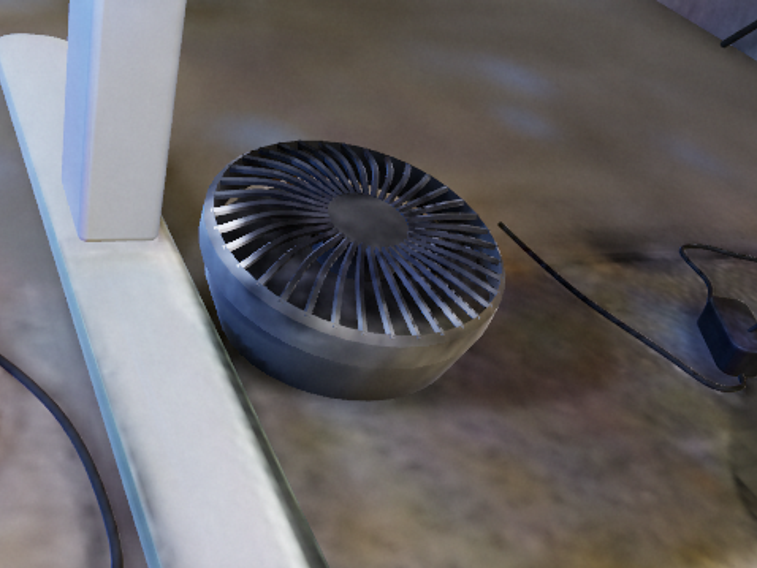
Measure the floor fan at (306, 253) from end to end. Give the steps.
Real size ≈ 19.2 cm
Edge pixels: (204, 202), (477, 339)
Size in pixels = sqrt((477 - 204)^2 + (339 - 202)^2) = 305 px
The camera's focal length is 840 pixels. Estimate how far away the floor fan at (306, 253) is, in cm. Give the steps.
Distance from the camera = focal length * real size / size in pixels = 840 * 19.2 / 305 = 52.9 cm
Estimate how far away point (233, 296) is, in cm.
50.2
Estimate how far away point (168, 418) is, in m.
0.440
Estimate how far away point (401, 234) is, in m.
0.563
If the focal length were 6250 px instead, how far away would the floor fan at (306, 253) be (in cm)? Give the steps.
Distance from the camera = focal length * real size / size in pixels = 6250 * 19.2 / 305 = 393.4 cm
